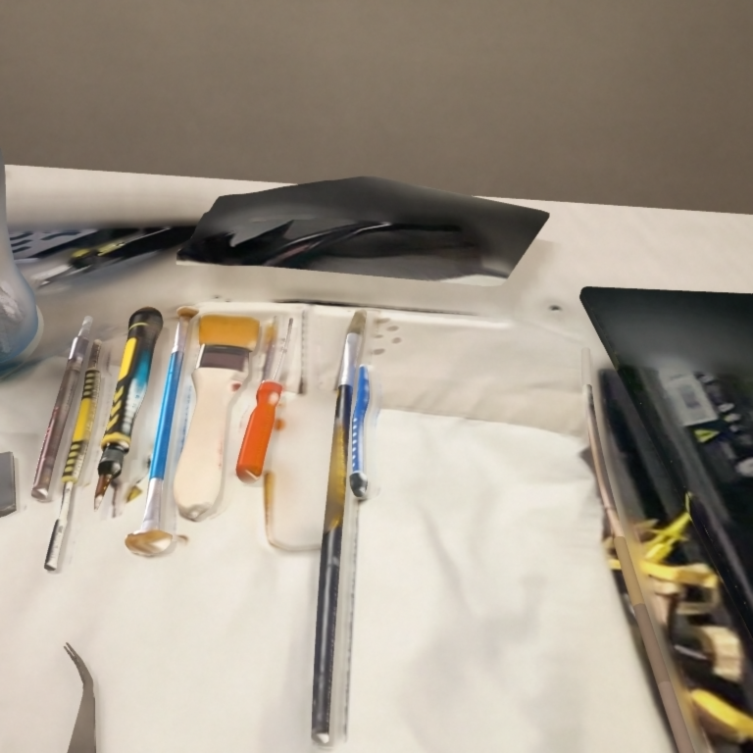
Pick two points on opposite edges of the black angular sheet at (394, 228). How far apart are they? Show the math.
Actual size: about 21.1 cm
Opposite edges: (202, 215), (535, 238)
Apparent size = sqrt((535 - 202)^2 + (238 - 215)^2) = 334 px
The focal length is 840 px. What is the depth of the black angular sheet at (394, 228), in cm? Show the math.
Distance = focal length * actual size / apparent size = 840 * 21.1 / 334 = 53.1 cm
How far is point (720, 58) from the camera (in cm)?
75.9
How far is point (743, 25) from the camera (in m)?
0.74
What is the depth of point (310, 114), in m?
0.77
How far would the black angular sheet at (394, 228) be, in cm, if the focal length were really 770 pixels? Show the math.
Distance = focal length * actual size / apparent size = 770 * 21.1 / 334 = 48.6 cm
